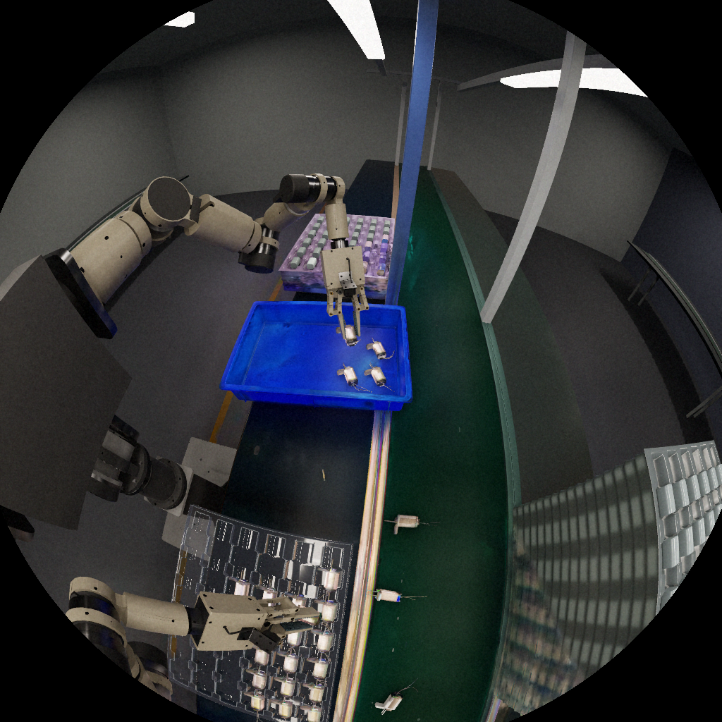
the belt rail at x=357, y=643 camera depth ... 31.1 cm
the spot at x=178, y=329 range from camera ... 175.9 cm
camera range to the spot at x=185, y=479 ... 53.5 cm
spatial distance the spot at x=422, y=368 to the belt rail at x=357, y=643 ... 68.2 cm
the spot at x=477, y=561 camera range ... 41.9 cm
far object the spot at x=202, y=407 vs the spot at x=456, y=468 ... the spot at x=202, y=407
distance from the spot at x=488, y=605 to the spot at x=456, y=468 ... 33.9 cm
